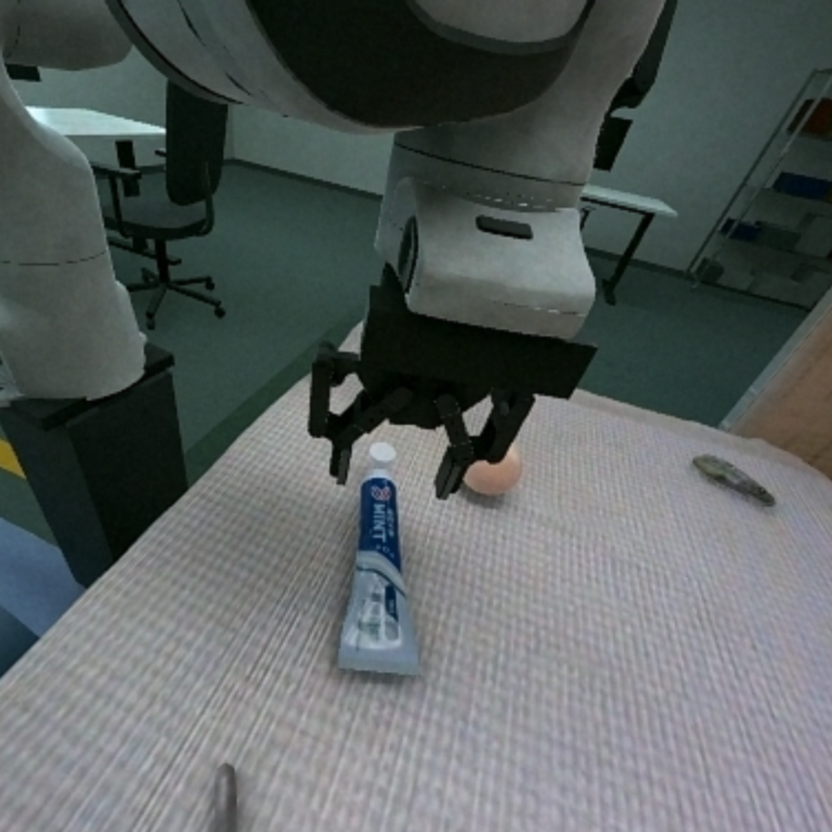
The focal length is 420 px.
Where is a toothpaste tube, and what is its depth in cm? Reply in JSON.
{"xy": [381, 633], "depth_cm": 29.7}
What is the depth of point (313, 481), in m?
0.43
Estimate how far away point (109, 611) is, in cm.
30.1
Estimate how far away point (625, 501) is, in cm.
47.7
